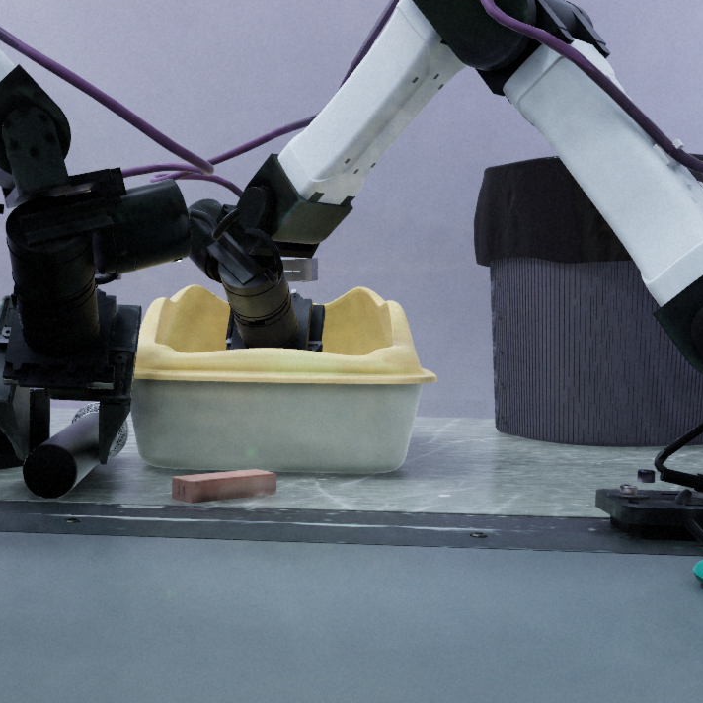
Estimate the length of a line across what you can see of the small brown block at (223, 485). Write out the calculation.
True size ≈ 7.9 cm
Endpoints: (171, 490), (276, 481)
Size in pixels = sqrt((276 - 171)^2 + (490 - 481)^2) = 105 px
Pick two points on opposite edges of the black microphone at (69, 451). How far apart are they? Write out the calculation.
True size ≈ 3.7 cm
Endpoints: (55, 435), (87, 472)
Size in pixels = sqrt((87 - 55)^2 + (472 - 435)^2) = 49 px
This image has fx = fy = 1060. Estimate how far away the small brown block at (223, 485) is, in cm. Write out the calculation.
Distance from the camera = focal length * true size / size in pixels = 1060 * 7.9 / 105 = 79.8 cm
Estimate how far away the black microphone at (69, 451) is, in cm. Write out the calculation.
Distance from the camera = focal length * true size / size in pixels = 1060 * 3.7 / 49 = 80.0 cm
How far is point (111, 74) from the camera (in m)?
1.451
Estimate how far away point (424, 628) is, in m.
0.430
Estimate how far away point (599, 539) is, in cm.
61.1
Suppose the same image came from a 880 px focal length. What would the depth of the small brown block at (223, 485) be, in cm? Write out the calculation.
Distance from the camera = focal length * true size / size in pixels = 880 * 7.9 / 105 = 66.2 cm
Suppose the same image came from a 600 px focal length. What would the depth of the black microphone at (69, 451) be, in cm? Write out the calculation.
Distance from the camera = focal length * true size / size in pixels = 600 * 3.7 / 49 = 45.3 cm
